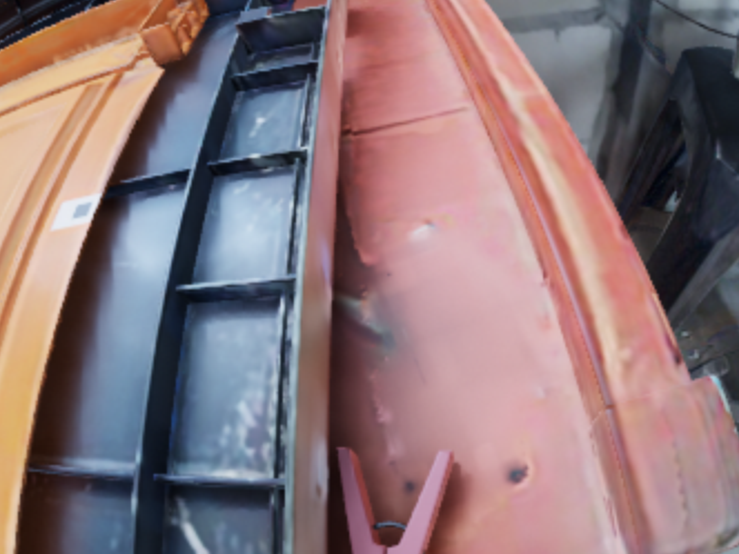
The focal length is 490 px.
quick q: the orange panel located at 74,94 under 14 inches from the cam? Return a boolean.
true
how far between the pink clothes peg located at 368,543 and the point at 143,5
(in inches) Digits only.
11.3
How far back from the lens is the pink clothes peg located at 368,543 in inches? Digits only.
4.2
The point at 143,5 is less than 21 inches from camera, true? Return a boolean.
true
